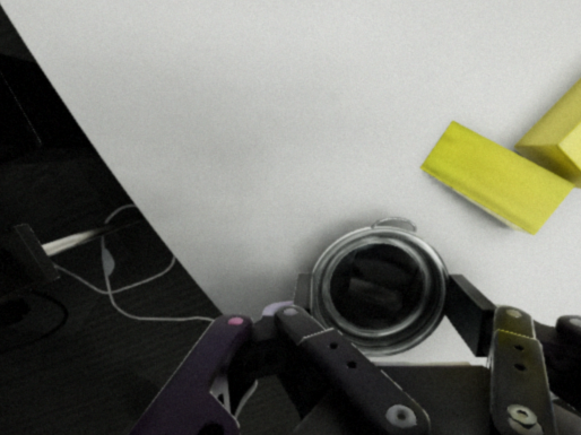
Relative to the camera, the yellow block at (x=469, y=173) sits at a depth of 157 mm.
